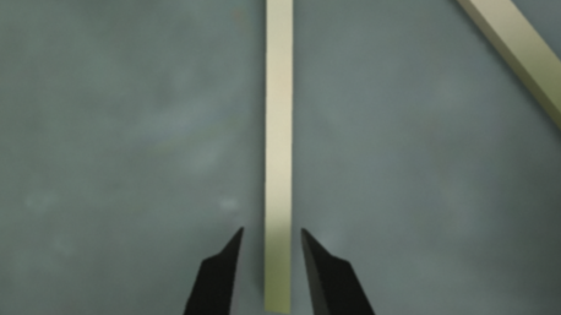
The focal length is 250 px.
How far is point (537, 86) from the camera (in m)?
0.123
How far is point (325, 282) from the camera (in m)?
0.078
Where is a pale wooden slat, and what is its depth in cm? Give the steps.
Position in the image: (278, 286)
Edge pixels: (267, 91), (292, 91)
Size in pixels = 292 - 267 = 25 px
True size: about 1.4 cm
Distance = focal length * true size / size in pixels = 250 * 1.4 / 25 = 14.0 cm
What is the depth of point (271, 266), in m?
0.139
